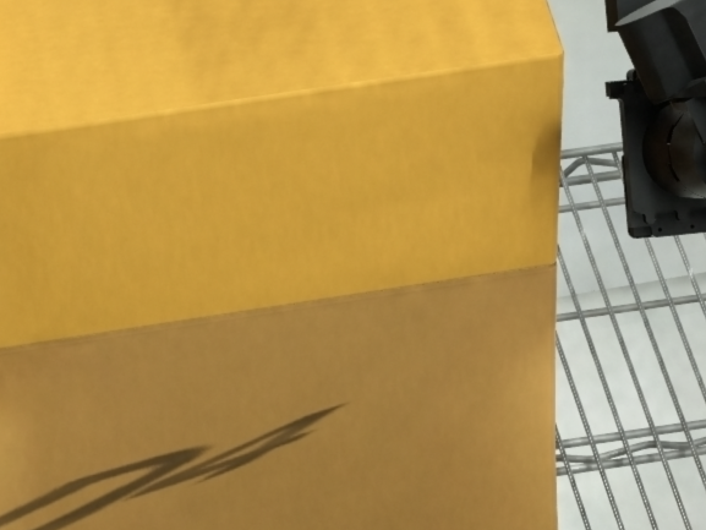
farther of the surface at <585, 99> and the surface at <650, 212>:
The surface at <585, 99>
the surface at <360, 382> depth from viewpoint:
2.10 m
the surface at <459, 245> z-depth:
2.05 m
